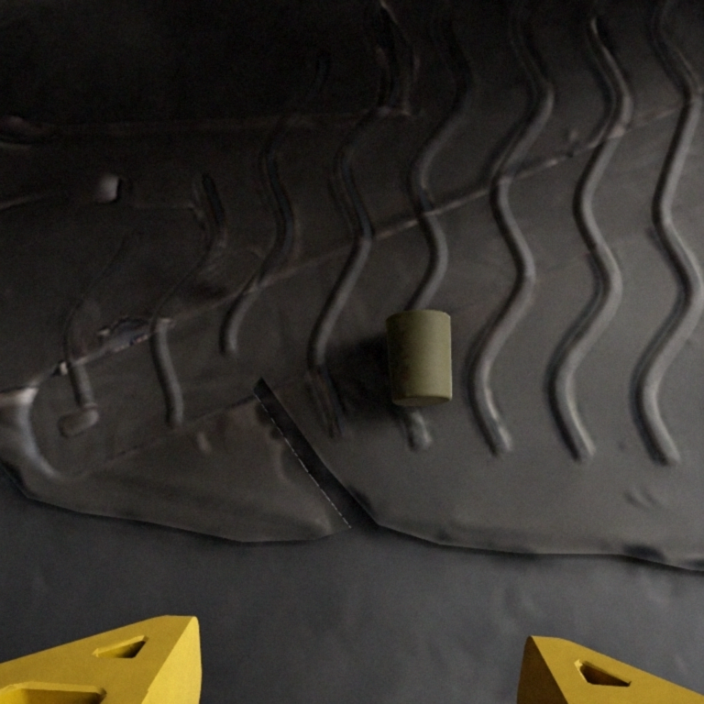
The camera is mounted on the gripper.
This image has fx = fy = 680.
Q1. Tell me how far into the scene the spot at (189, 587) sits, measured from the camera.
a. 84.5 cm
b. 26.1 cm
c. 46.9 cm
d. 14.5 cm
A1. d

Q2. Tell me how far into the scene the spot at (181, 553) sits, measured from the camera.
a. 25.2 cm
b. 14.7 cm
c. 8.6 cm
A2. b

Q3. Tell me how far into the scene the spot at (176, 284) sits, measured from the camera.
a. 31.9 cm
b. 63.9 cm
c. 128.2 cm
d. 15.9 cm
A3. d

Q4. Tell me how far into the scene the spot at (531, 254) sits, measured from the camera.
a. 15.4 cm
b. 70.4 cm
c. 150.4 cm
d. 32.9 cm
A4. a

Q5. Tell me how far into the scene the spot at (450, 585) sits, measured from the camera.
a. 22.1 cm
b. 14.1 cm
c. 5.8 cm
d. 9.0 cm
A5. b

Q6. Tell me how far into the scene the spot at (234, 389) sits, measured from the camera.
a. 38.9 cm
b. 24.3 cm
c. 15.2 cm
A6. c

